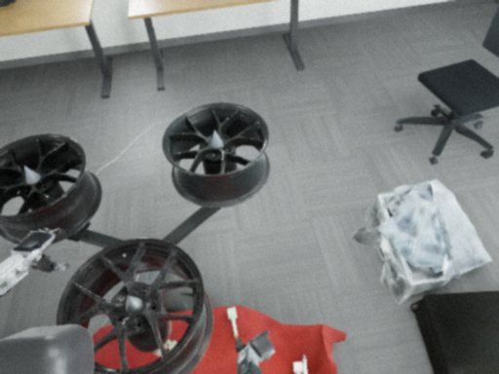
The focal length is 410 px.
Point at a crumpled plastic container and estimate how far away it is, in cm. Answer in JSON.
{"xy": [453, 238], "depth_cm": 226.9}
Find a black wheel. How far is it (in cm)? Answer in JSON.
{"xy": [111, 263], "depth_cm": 139.0}
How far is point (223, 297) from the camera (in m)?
2.345
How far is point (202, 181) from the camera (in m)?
1.644
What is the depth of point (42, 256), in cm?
113.6
